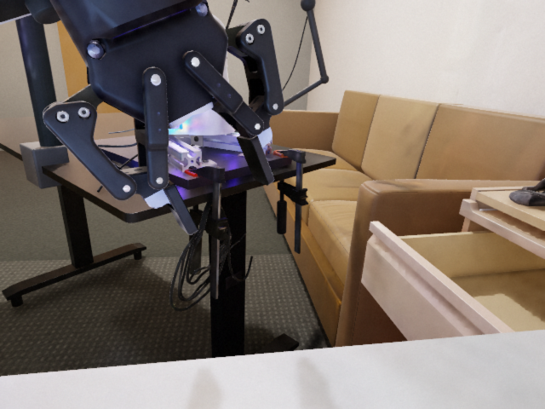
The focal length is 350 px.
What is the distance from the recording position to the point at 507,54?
1333 millimetres

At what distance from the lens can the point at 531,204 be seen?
657 mm

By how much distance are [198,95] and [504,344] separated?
269mm

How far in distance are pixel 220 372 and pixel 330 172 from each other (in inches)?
71.98

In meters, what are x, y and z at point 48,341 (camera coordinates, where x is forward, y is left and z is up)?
(1.265, 0.817, -0.500)

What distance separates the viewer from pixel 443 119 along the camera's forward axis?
4.782 feet

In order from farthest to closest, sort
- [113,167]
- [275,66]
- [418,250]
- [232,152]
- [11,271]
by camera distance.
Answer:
[11,271] > [232,152] > [418,250] > [275,66] > [113,167]

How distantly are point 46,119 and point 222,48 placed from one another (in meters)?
0.103

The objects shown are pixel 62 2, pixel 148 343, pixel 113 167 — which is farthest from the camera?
pixel 148 343

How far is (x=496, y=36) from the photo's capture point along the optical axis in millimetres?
1380

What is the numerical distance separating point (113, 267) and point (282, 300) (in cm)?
87.5

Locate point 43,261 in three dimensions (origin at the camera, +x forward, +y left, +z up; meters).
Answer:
(1.770, 1.174, -0.290)

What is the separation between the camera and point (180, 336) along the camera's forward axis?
131.7cm

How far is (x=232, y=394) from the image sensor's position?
198mm

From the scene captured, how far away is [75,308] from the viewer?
4.733ft

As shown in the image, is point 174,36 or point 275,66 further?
point 275,66

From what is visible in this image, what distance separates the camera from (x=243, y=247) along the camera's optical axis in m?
0.860

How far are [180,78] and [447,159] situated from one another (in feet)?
4.629

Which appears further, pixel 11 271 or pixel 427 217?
pixel 11 271

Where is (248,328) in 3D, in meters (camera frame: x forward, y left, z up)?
(1.372, 0.096, -0.491)

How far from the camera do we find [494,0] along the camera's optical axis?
4.561 feet

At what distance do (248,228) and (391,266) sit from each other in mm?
1629

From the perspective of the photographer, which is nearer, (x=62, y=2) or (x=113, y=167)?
(x=62, y=2)
